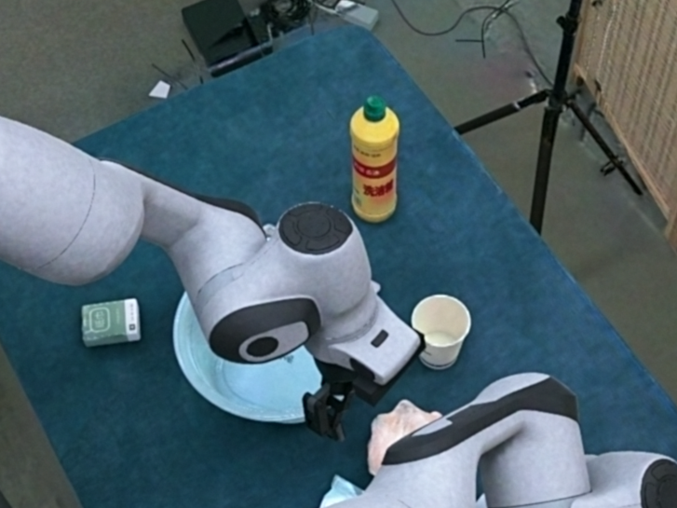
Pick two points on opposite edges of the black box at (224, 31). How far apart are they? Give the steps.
Real size ≈ 13.9 cm
Edge pixels: (196, 46), (248, 20)
Size in the image = √((248 - 196)² + (46 - 20)²) = 58 px
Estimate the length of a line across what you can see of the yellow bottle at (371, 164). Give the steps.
Real size ≈ 5.9 cm
Edge pixels: (352, 164), (396, 164)
Size in the image = 396 - 352 = 44 px
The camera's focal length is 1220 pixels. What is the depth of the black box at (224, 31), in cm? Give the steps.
Depth = focal length × real size / size in the image = 1220 × 13.9 / 58 = 292.4 cm
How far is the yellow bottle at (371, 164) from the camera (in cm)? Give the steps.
Depth = focal length × real size / size in the image = 1220 × 5.9 / 44 = 163.6 cm
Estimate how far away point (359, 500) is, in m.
0.879
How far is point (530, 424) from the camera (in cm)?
106.8
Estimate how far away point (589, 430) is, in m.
1.564
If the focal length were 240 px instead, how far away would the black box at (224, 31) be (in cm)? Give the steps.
Depth = focal length × real size / size in the image = 240 × 13.9 / 58 = 57.5 cm
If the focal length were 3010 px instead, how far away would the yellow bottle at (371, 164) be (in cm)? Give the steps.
Depth = focal length × real size / size in the image = 3010 × 5.9 / 44 = 403.6 cm
